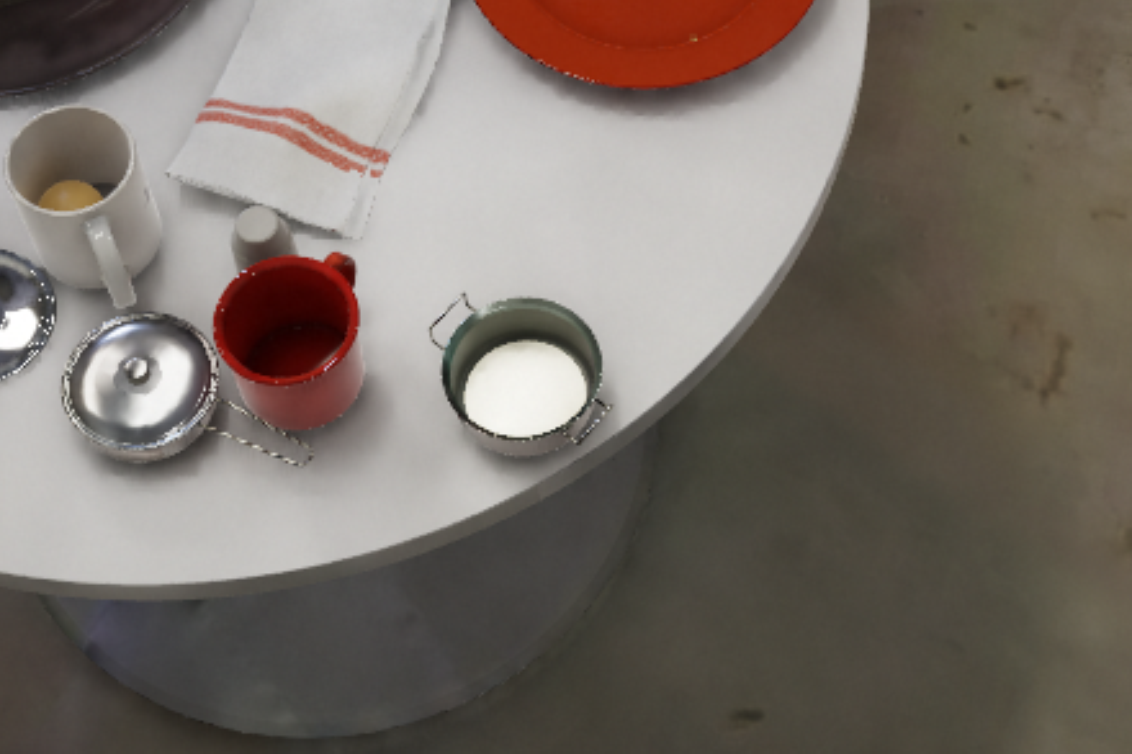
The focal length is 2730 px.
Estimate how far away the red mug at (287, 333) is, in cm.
172.0
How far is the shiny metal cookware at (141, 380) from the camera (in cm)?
168.4
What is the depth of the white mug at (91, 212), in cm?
172.9
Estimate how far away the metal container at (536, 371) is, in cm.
168.5
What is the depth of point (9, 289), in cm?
175.9
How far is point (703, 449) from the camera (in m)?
2.529
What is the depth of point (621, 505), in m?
2.479
